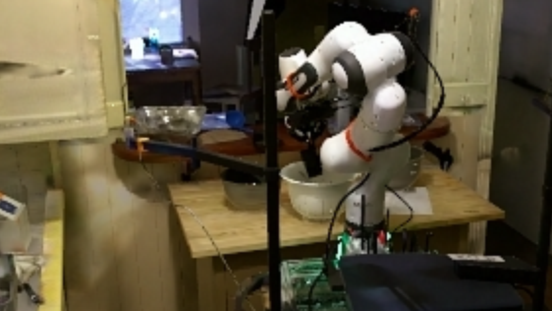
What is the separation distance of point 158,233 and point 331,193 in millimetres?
889

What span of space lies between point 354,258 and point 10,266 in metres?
0.862

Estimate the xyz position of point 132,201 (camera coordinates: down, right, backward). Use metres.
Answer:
(0.176, -0.535, -2.908)

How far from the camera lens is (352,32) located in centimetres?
187.0

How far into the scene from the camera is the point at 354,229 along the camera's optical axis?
6.872ft

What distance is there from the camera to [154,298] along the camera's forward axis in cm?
303.9

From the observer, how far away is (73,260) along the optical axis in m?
2.917

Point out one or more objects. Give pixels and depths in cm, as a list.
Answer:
- cabinet door (44, 69): 219.1 cm
- storage tub lid (386, 282): 181.2 cm

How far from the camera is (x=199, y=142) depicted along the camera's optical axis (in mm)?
2793

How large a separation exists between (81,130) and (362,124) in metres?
0.853

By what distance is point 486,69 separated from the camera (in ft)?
10.184

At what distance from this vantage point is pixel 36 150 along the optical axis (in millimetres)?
2766

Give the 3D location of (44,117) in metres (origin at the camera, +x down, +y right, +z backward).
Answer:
(-0.107, -0.652, -2.227)

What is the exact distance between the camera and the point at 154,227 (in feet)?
9.701
